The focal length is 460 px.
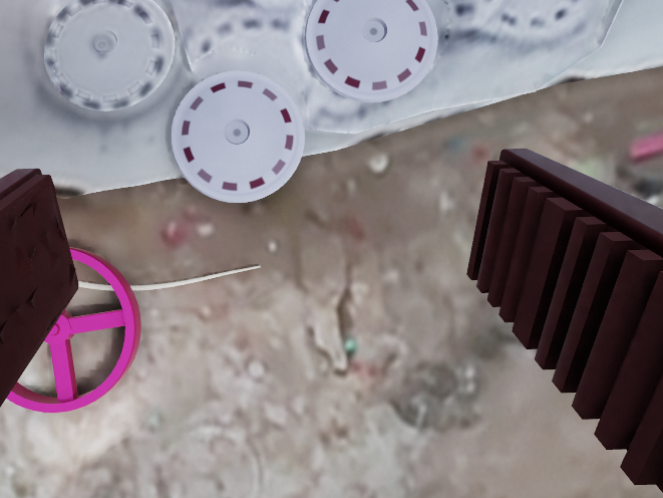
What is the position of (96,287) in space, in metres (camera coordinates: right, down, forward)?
(-0.095, 0.015, 0.172)

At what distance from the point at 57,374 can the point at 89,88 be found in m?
0.11

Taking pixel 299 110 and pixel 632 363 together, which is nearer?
pixel 632 363

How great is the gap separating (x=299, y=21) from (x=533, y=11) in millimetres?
95

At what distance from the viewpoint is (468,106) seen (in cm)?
19.7

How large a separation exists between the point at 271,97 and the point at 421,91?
0.199ft

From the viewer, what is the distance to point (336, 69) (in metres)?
0.18

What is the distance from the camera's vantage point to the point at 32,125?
156 mm

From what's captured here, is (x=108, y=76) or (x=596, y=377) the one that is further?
(x=108, y=76)

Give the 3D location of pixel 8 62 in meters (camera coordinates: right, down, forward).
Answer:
(-0.124, -0.071, 0.159)

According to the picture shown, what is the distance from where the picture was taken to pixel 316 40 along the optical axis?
0.605 ft

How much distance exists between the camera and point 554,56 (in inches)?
7.99

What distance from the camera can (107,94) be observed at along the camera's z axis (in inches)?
6.64

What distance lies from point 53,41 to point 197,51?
2.25 inches

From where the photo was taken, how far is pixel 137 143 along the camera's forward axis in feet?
0.57

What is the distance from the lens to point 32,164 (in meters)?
0.15

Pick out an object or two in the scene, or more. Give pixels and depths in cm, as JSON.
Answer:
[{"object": "loose white disc", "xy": [124, 55], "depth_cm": 16.8}]

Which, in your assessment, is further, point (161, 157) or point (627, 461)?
point (161, 157)
